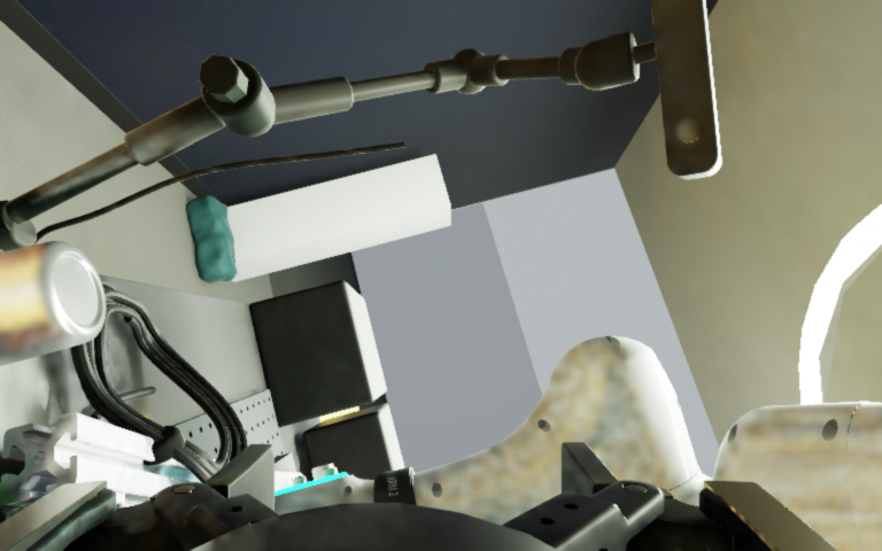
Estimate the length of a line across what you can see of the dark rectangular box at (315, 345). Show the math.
Real span ≈ 18.8 cm
Endpoints: (302, 290), (332, 413)
Apparent span = √((332 − 302)² + (413 − 290)²) = 127 px
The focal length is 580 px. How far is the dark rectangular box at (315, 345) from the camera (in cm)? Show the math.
Depth = focal length × real span ÷ apparent span = 580 × 18.8 ÷ 127 = 85.9 cm
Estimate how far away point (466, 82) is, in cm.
49.5
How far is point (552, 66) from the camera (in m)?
0.429
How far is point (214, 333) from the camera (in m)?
0.709
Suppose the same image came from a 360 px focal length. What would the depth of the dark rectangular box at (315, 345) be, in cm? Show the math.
Depth = focal length × real span ÷ apparent span = 360 × 18.8 ÷ 127 = 53.3 cm
